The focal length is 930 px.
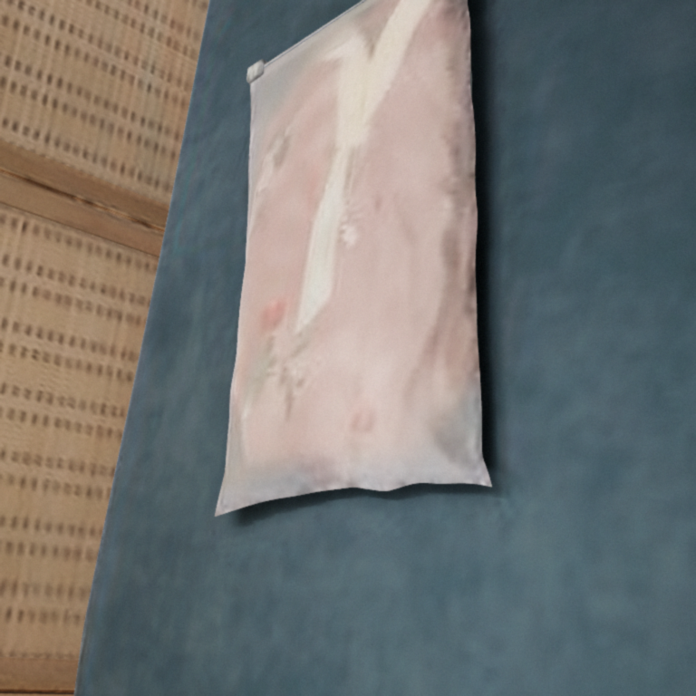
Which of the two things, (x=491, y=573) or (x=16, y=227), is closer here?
(x=491, y=573)

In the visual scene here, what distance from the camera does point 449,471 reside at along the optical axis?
0.394 metres

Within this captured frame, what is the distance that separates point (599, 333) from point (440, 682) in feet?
0.517

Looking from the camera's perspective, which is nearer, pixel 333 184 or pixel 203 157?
pixel 333 184

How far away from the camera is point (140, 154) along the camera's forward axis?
102.5cm

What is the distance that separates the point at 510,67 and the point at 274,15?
0.241 m

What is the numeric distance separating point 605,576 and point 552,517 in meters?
0.033

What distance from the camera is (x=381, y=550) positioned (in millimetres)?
427

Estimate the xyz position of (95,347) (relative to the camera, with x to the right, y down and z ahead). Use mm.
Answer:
(-265, 0, 970)

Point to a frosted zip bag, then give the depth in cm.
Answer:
(367, 323), 43.8 cm

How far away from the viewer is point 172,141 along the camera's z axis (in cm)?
105.3

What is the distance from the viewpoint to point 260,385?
0.490 meters

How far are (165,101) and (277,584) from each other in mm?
720

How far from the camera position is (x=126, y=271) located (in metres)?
1.003

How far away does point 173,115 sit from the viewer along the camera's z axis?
3.461 ft

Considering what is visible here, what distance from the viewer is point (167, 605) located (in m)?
0.547

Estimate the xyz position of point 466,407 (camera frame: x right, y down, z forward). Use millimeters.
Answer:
(50, 25, 393)

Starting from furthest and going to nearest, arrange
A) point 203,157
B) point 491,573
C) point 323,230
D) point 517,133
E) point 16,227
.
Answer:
point 16,227 → point 203,157 → point 323,230 → point 517,133 → point 491,573
